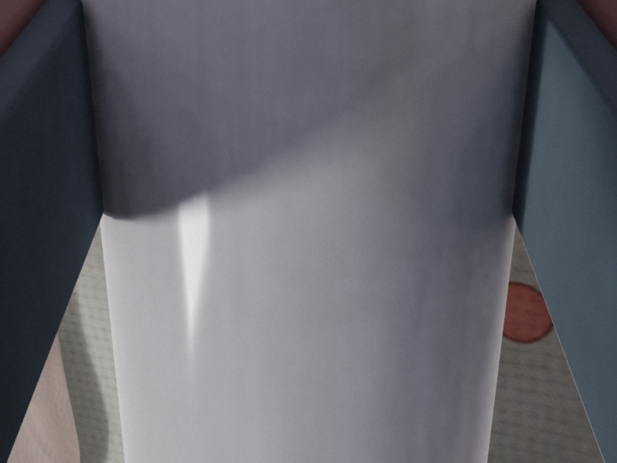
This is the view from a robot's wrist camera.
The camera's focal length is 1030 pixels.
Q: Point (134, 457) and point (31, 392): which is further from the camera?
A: Point (134, 457).
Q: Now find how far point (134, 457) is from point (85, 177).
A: About 34 mm.
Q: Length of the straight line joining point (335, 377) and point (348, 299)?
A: About 8 mm.
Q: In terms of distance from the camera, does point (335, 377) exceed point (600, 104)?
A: Yes.
